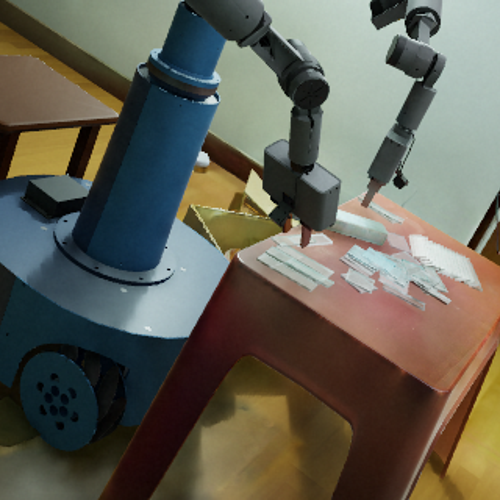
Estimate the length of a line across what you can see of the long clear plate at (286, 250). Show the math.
True span ≈ 9.3 cm
Edges: (282, 246), (331, 275)
Span in pixels = √((331 − 282)² + (275 − 246)²) = 57 px
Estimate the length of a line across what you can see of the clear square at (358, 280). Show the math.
True span ≈ 4.9 cm
Edges: (346, 274), (373, 287)
Span in pixels = √((373 − 346)² + (287 − 274)²) = 30 px
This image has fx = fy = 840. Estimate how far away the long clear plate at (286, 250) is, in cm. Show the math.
Distance = focal length × true span ÷ span in pixels = 840 × 9.3 ÷ 57 = 137.1 cm
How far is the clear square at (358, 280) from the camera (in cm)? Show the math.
Distance = focal length × true span ÷ span in pixels = 840 × 4.9 ÷ 30 = 137.2 cm
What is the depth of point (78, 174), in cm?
197.2
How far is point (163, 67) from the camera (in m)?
1.470
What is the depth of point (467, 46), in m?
2.569
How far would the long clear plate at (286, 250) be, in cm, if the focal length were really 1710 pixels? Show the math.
Distance = focal length × true span ÷ span in pixels = 1710 × 9.3 ÷ 57 = 279.0 cm
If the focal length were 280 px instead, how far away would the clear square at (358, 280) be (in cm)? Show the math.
Distance = focal length × true span ÷ span in pixels = 280 × 4.9 ÷ 30 = 45.7 cm
